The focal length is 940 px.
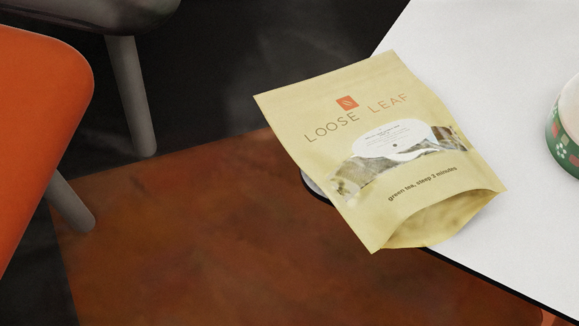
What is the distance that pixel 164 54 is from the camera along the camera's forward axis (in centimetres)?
180.6

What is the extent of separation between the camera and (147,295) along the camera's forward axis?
1.527 m

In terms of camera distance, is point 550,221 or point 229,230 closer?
point 550,221

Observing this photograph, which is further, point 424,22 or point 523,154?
point 424,22

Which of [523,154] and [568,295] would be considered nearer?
[568,295]

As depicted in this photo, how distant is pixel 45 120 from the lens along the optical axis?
1.162m

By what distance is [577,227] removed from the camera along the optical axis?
905 mm

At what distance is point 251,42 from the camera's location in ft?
6.018

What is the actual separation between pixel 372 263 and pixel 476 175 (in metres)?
0.719

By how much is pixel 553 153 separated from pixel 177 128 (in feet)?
2.964

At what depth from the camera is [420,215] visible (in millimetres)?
886

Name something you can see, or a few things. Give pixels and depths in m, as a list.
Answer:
- yellow bag (385,192): 0.856 m

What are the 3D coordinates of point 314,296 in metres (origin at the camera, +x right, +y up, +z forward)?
(0.040, -0.219, 1.541)

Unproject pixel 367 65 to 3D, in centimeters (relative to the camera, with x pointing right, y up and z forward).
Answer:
(8.4, 10.4, 100.0)

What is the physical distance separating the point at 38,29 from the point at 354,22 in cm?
62.2

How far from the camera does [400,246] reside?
33.99 inches

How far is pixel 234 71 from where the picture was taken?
179.3cm

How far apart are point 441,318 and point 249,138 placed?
47.4cm
